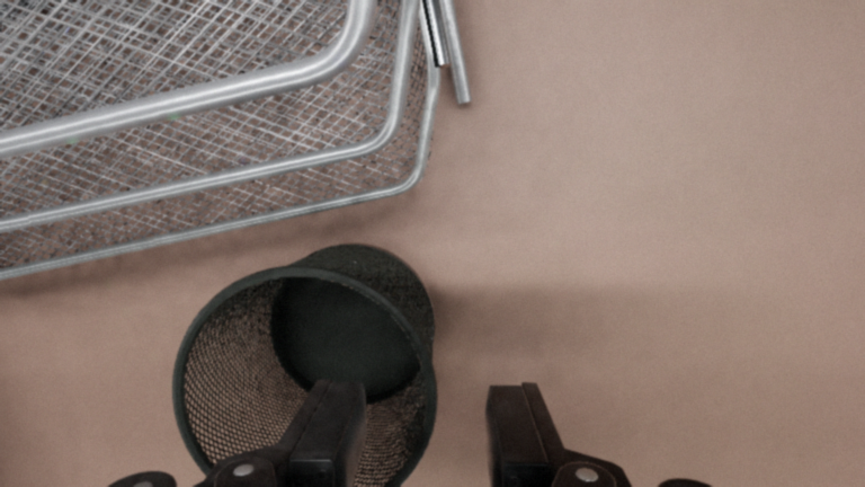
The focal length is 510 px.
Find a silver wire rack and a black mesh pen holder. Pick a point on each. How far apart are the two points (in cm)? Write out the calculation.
Silver wire rack: at (110, 118), depth ≈ 9.2 cm
Black mesh pen holder: at (324, 334), depth ≈ 26.3 cm
Difference in the image plane ≈ 7.0 cm
Depth difference = 26.3 - 9.2 = 17.1 cm
Total distance = √(difference in the image plane² + depth difference²) = √(7.0² + 17.1²) = 18.5 cm
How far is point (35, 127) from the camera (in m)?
0.094
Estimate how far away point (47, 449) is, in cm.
27.9
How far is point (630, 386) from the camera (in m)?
0.264
